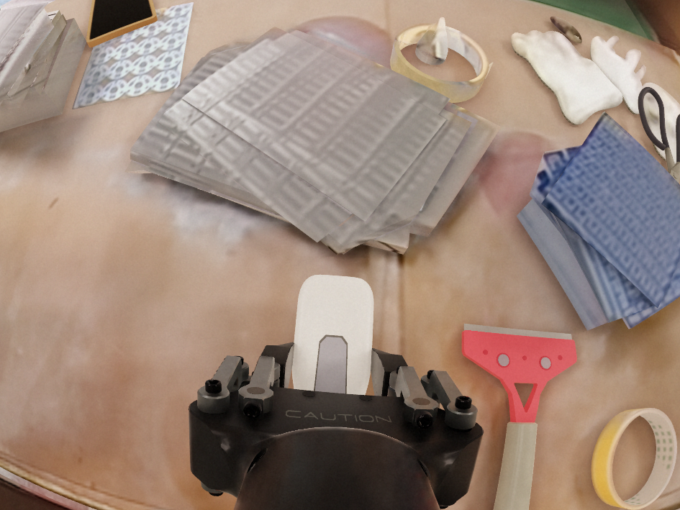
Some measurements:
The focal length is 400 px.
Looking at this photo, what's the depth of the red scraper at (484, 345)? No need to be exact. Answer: Approximately 0.28 m.
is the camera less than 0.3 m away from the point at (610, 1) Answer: No.
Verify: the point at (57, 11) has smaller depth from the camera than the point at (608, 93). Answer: Yes.
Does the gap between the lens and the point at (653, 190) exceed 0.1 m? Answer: Yes.
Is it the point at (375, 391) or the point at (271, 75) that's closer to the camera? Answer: The point at (375, 391).
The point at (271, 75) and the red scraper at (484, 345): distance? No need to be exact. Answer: Approximately 0.28 m.
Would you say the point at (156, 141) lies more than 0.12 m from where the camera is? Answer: Yes.
